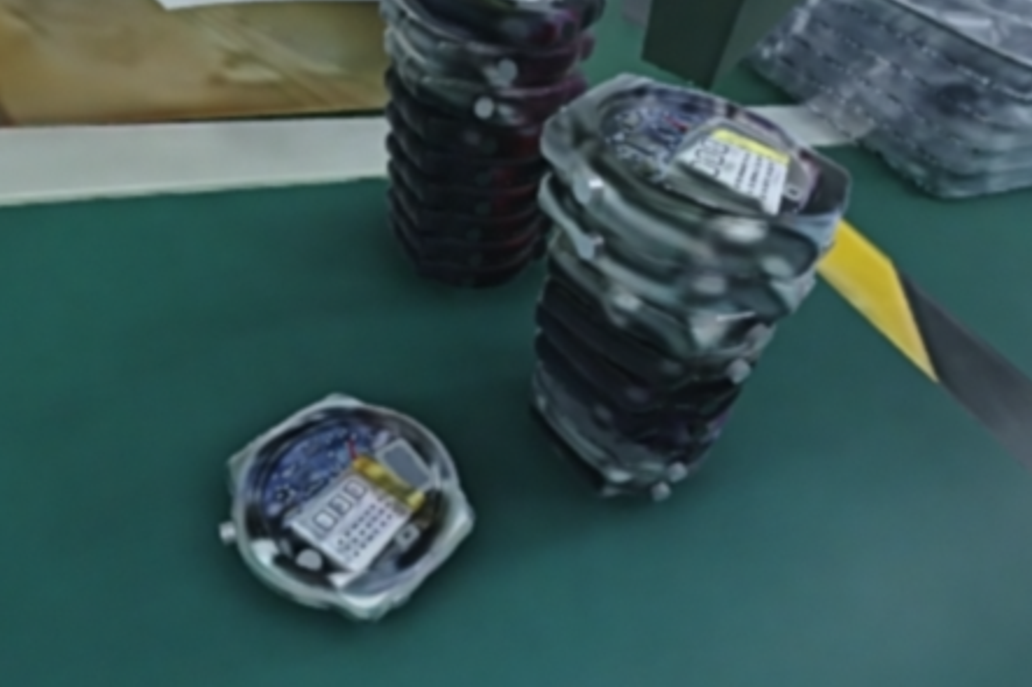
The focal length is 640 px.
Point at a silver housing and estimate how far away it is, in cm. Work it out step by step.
Pixel: (327, 504)
Endpoints: (265, 582), (421, 426)
Size in the image = sqrt((421 - 265)^2 + (582 - 426)^2) = 221 px
Physical size ≈ 4.3 cm
Depth = focal length * physical size / size in the image = 640 * 4.3 / 221 = 12.5 cm
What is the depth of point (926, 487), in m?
0.177
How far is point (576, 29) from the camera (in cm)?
14.1
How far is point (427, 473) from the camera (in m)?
0.139
